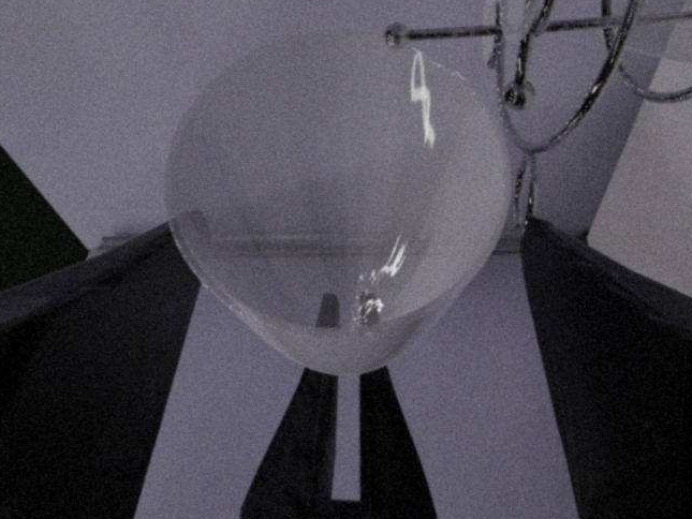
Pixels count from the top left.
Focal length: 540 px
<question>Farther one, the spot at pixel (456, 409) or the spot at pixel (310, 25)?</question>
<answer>The spot at pixel (456, 409).</answer>
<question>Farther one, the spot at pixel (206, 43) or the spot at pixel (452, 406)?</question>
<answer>The spot at pixel (452, 406).</answer>
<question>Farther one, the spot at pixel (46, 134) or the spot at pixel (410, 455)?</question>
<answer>The spot at pixel (46, 134).</answer>
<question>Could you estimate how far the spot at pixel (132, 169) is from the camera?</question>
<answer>864 mm.</answer>
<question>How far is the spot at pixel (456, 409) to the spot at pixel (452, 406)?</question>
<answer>7 mm.</answer>
